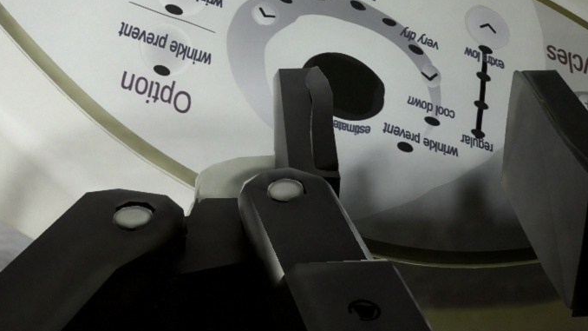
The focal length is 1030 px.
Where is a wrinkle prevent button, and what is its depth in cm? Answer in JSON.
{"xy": [168, 58], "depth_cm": 36.5}
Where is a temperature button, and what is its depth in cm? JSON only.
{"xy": [488, 27], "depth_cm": 42.3}
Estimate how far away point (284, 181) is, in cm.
12.3
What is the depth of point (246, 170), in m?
0.138
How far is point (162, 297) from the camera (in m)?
0.115
